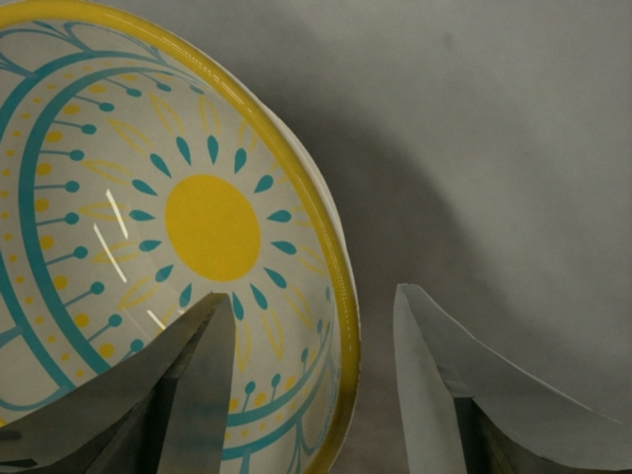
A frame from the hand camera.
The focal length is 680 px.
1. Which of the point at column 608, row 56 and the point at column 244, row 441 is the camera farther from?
the point at column 244, row 441
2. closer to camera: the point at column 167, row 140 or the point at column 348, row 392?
the point at column 348, row 392
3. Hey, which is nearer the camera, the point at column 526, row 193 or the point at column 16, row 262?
the point at column 526, row 193
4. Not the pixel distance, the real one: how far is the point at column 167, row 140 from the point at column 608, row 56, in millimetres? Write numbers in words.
one hundred seven millimetres
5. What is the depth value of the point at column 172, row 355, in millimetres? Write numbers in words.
one hundred two millimetres
